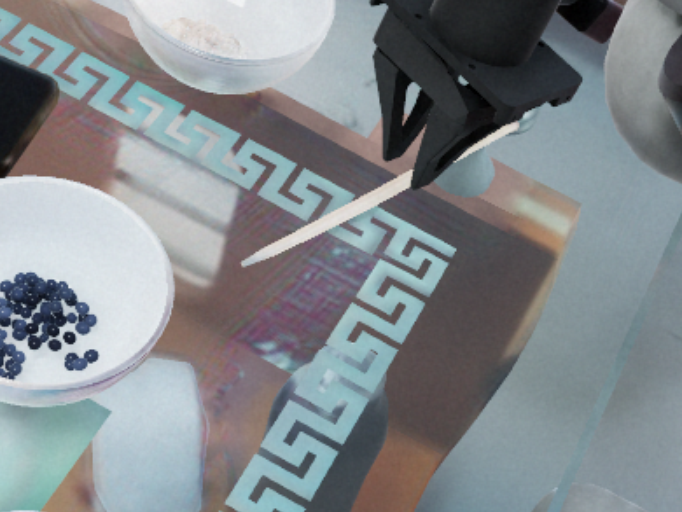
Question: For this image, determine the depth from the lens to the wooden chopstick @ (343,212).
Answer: about 82.4 cm

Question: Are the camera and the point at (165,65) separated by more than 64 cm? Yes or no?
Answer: yes

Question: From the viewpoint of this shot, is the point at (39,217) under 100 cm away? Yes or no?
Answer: yes

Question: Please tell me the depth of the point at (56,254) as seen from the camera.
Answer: about 74.0 cm

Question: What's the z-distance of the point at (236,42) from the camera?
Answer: about 87.6 cm

